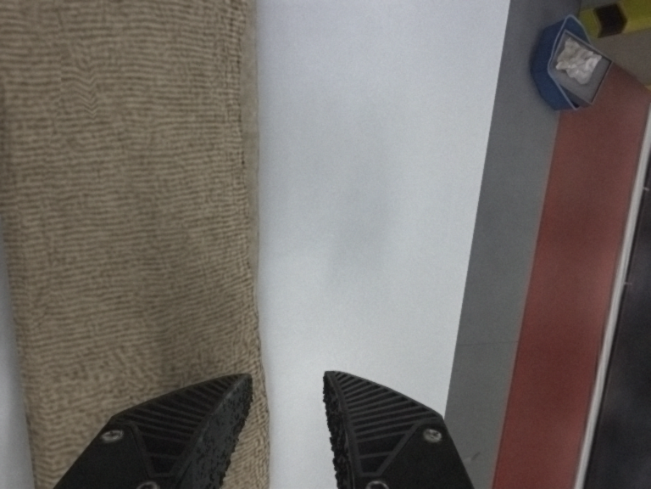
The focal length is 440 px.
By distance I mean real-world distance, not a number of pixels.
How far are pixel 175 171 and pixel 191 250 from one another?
0.089 ft

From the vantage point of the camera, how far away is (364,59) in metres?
0.21

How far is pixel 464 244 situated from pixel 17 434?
23.2 centimetres

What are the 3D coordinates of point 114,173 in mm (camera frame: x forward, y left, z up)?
(139, 66, 22)

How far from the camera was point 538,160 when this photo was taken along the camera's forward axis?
5.649 ft

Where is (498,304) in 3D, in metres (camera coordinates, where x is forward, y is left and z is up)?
(1.706, -0.669, -0.230)

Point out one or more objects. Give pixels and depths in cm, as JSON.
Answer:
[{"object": "grey tray", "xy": [580, 96], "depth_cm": 162.1}, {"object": "blue bin", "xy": [552, 87], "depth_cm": 160.4}, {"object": "paper", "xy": [580, 64], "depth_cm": 159.9}]

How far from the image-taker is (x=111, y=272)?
0.471 feet

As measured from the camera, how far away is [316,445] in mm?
225

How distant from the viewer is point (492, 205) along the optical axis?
1.59m

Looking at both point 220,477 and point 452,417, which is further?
point 452,417

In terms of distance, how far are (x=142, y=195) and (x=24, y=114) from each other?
3.9 centimetres

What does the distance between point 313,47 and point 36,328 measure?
15.0 centimetres

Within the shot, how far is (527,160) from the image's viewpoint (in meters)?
1.68

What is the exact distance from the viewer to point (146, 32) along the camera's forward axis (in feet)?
0.44

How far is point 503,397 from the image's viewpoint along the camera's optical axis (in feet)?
5.99

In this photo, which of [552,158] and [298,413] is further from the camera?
[552,158]

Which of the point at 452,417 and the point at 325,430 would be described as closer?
the point at 325,430
